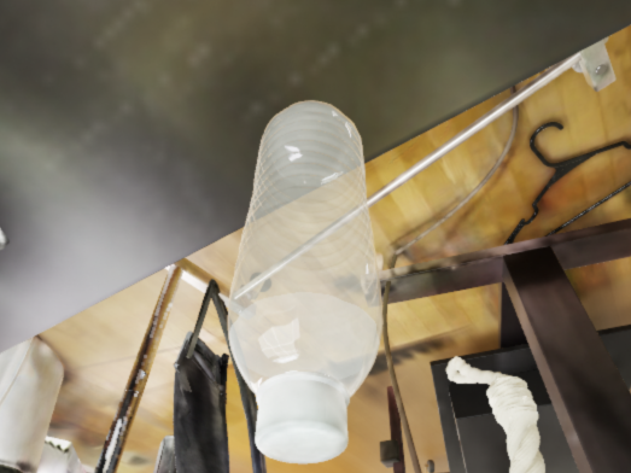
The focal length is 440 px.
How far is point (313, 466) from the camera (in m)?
1.761
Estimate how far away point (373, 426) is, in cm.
151.7
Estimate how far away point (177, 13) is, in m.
0.222
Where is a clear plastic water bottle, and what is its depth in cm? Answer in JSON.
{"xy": [309, 191], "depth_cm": 18.2}
